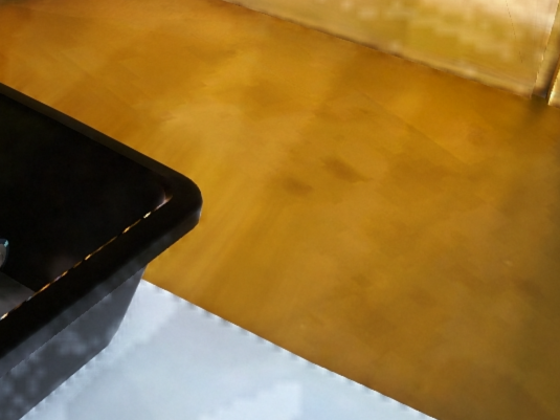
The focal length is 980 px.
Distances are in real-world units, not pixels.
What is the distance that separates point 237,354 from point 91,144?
74 mm

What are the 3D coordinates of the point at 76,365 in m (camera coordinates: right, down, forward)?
(-0.053, 0.041, 0.253)

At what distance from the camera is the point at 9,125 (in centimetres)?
27.3

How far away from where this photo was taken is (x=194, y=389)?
0.879 ft

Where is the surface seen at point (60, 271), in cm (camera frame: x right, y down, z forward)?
(-6.3, 1.8, 27.6)

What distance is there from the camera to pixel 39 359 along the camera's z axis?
227mm

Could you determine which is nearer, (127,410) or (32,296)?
(32,296)

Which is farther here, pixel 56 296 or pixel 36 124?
pixel 36 124

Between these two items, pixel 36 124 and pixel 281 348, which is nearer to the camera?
pixel 36 124

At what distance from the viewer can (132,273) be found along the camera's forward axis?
229 millimetres

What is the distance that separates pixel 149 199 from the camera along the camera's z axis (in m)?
0.257

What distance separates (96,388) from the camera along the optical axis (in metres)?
0.260

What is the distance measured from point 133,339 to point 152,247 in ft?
0.178

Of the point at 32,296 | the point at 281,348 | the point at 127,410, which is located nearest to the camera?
the point at 32,296

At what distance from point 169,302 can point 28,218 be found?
0.164ft

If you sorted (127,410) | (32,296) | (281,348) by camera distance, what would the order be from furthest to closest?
1. (281,348)
2. (127,410)
3. (32,296)

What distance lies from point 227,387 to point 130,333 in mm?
33

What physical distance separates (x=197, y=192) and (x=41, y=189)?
0.050m

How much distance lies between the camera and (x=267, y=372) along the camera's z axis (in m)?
0.280

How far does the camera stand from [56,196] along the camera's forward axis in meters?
0.271

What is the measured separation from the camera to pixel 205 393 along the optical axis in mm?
268

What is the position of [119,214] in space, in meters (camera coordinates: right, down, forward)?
(-0.043, 0.001, 0.263)

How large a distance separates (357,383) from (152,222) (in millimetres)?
85
